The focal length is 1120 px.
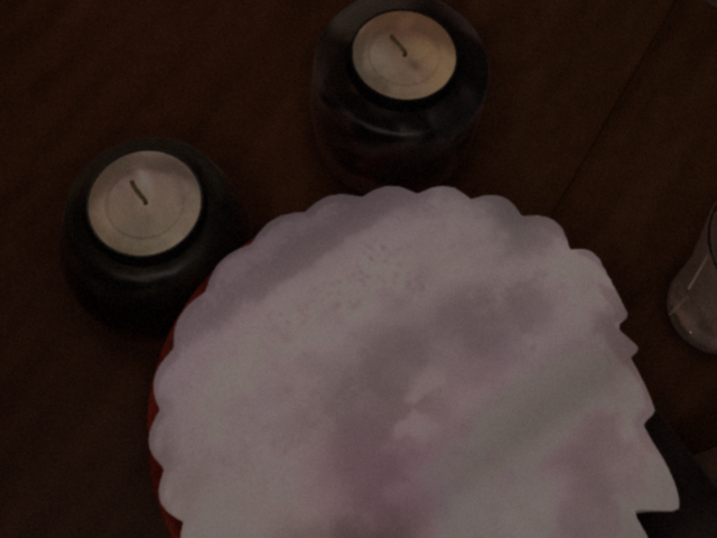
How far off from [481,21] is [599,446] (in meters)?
0.216

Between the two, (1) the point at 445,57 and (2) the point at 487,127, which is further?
(2) the point at 487,127

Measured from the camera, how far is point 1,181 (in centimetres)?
44.2

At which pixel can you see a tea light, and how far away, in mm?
[155,204], 377 mm

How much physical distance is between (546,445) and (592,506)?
2.2 centimetres

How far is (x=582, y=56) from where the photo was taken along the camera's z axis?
47.9 cm

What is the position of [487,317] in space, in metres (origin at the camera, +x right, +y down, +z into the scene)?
(0.041, 0.016, 0.358)

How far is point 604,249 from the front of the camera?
44.7cm

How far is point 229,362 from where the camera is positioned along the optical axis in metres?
0.347

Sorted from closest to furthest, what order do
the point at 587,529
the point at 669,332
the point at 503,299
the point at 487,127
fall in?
the point at 587,529
the point at 503,299
the point at 669,332
the point at 487,127

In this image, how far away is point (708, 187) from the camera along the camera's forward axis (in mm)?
460

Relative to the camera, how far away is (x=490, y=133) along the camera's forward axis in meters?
0.463

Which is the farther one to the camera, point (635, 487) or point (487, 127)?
point (487, 127)

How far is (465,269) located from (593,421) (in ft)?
0.207

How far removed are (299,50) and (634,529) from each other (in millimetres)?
245

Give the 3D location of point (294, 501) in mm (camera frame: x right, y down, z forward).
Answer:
(-19, 68, 330)

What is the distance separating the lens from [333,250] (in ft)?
1.195

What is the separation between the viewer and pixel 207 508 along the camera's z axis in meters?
0.325
